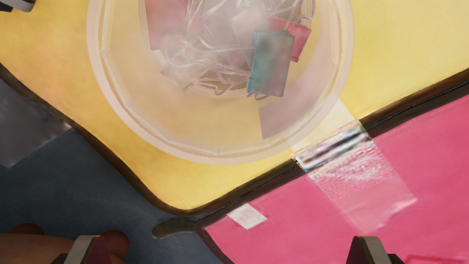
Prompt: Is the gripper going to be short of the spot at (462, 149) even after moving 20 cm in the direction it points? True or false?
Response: false

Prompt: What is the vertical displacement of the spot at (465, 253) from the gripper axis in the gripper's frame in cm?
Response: 14.6 down

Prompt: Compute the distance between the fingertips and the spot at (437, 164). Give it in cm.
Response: 18.9

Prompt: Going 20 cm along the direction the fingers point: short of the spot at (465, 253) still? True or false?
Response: false

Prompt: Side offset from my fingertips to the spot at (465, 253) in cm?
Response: 20.9 to the right

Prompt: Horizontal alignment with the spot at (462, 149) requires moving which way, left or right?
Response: right

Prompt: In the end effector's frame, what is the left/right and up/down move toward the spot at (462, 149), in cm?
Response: 16.2 to the right, then 3.2 down

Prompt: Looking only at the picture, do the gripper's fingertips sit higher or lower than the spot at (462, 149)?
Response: lower

